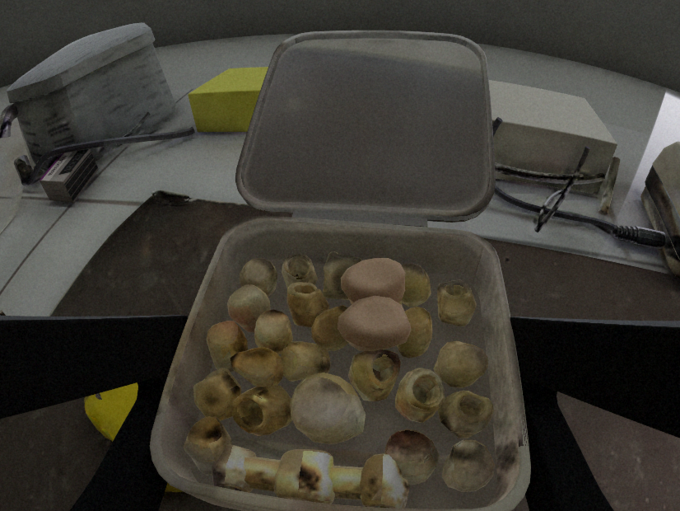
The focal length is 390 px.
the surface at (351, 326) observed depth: 67 millimeters
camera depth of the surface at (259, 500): 47 millimeters
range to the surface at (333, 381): 63 millimeters
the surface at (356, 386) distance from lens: 66 millimeters
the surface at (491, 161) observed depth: 86 millimeters
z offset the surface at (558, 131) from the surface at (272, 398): 160 millimeters
